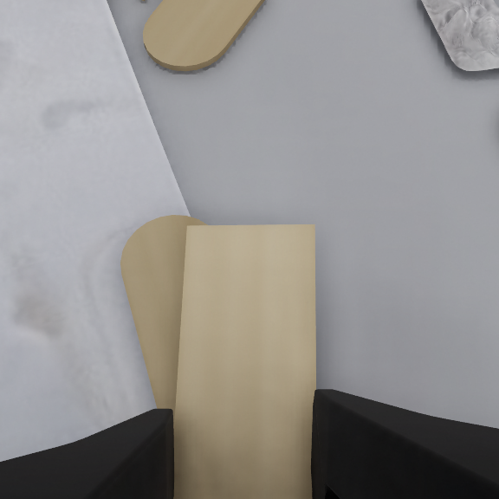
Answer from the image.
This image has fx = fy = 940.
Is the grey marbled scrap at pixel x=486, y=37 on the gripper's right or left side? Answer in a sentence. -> For alignment with the grey marbled scrap at pixel x=486, y=37, the direction of travel is right.
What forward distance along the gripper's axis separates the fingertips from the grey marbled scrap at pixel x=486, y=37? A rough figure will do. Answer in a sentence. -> Along the gripper's pointing direction, the grey marbled scrap at pixel x=486, y=37 lies ahead of the fingertips by 8 centimeters.
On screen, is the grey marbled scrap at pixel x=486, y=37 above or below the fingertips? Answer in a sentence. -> The grey marbled scrap at pixel x=486, y=37 appears above the fingertips in the picture.
